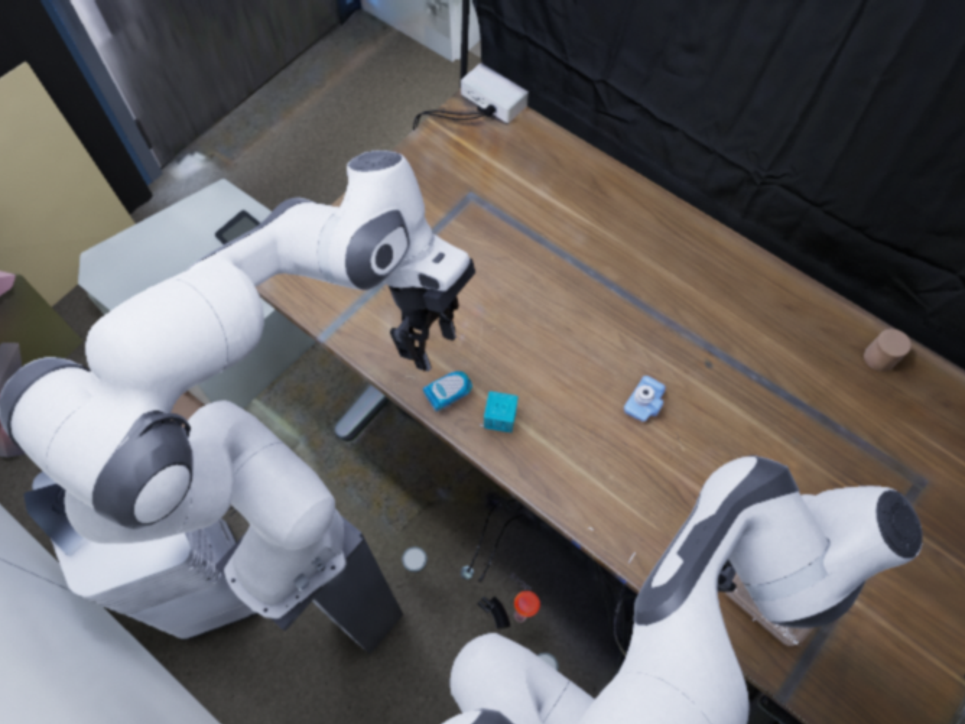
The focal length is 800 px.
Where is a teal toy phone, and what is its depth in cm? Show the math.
Position in the image: (438, 395)
Edge pixels: (429, 401), (469, 379)
Apparent span = sqrt((469 - 429)^2 + (401 - 379)^2) = 46 px
Physical span ≈ 8.8 cm
Distance from the camera = focal length * physical span / apparent span = 800 * 8.8 / 46 = 153.0 cm
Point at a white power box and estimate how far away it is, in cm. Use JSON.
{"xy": [513, 100], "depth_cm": 177.1}
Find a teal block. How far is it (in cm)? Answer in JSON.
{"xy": [504, 409], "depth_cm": 146.8}
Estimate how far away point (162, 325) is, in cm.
77.4
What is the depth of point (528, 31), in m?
1.802
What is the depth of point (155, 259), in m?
2.373
